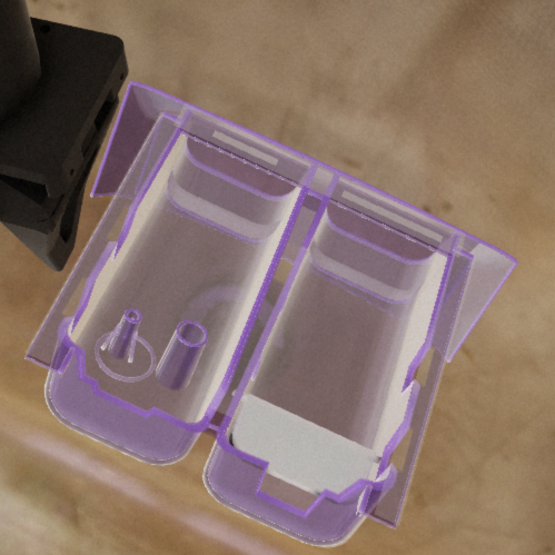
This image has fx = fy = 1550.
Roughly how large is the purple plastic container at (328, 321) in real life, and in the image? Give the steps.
Actual size ≈ 17.8 cm
Edge pixels: (83, 248), (433, 406)
Apparent size = sqrt((433 - 83)^2 + (406 - 248)^2) = 384 px
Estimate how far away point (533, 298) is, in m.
0.857
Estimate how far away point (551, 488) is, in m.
0.829
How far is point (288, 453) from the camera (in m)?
0.709
